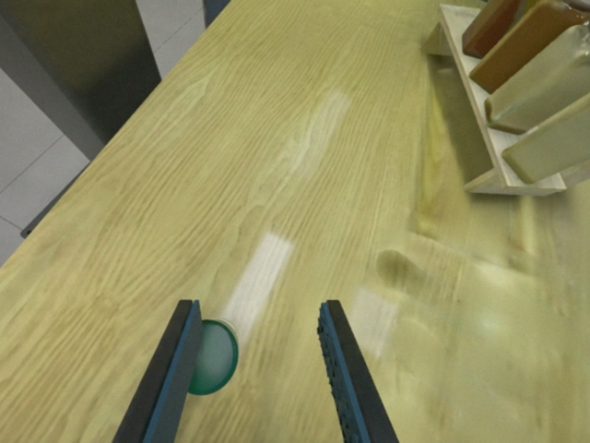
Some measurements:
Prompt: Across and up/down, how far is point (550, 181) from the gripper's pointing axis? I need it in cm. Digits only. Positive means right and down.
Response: (+29.9, -1.7)

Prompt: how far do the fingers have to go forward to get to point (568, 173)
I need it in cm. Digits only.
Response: 17.5

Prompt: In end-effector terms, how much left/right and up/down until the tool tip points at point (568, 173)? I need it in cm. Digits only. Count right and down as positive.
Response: (+32.3, -2.3)

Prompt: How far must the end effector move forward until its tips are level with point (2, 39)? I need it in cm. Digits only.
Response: 21.0

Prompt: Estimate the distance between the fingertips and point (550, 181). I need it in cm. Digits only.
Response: 34.3

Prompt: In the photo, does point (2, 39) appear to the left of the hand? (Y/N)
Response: Y

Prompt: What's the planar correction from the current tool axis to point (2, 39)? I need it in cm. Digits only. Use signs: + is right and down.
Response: (-25.4, -14.7)

